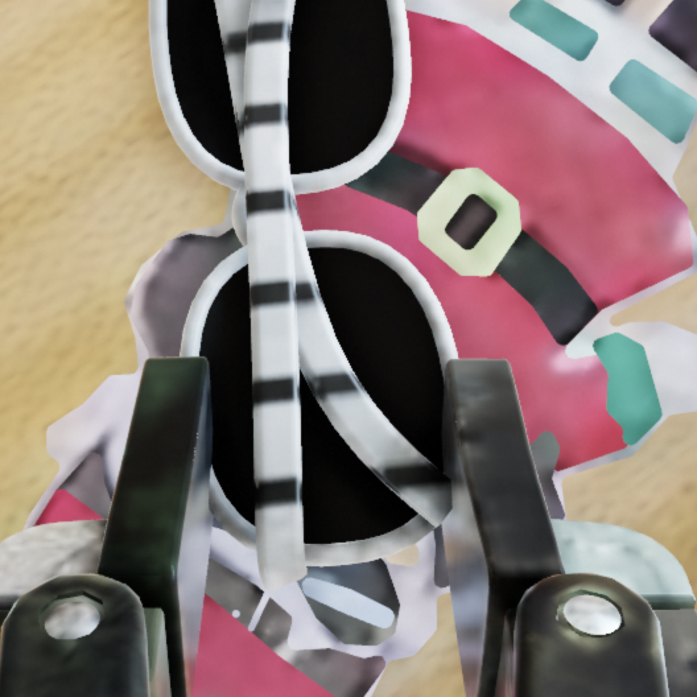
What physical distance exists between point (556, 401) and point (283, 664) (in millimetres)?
57

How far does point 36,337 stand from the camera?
0.181 meters

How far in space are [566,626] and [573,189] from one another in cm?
10.3

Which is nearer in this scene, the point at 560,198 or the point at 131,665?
the point at 131,665

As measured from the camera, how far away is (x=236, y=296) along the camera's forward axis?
0.149 meters

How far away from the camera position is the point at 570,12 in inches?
7.49

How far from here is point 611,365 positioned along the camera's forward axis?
183 mm

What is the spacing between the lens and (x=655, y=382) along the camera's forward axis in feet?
0.600

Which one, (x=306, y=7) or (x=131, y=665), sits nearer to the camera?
(x=131, y=665)

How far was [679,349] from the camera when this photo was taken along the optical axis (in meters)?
0.184

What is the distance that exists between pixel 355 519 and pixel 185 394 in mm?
25

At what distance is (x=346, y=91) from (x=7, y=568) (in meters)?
0.079

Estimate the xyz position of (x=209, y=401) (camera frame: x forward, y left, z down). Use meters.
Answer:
(0.136, 0.016, 0.006)

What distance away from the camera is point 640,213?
0.611 ft

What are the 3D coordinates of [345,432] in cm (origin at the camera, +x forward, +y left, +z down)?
(13.2, 0.0, 0.9)

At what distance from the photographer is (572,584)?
10.1 cm

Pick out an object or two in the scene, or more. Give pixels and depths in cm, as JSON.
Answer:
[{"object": "striped sunglasses", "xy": [235, 61], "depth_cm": 14.4}]

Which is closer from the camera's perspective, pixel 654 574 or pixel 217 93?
pixel 654 574
